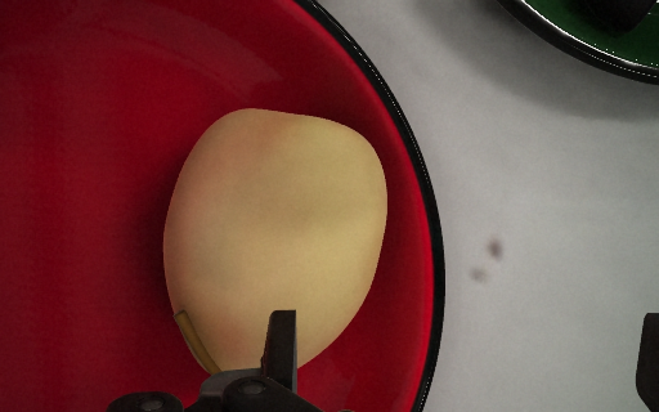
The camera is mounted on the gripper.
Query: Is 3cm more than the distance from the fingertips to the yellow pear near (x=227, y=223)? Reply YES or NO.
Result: NO
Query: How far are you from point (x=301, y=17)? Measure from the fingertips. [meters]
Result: My estimate: 0.114m.
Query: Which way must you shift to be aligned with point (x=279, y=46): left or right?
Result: Left, as far as I can tell.
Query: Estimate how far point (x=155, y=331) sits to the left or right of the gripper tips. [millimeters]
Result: 99mm to the left, roughly.
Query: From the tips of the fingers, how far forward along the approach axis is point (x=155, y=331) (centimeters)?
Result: Point (x=155, y=331): 7.1cm.
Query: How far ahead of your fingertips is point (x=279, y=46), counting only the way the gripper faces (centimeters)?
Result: That'd be 8.3cm.
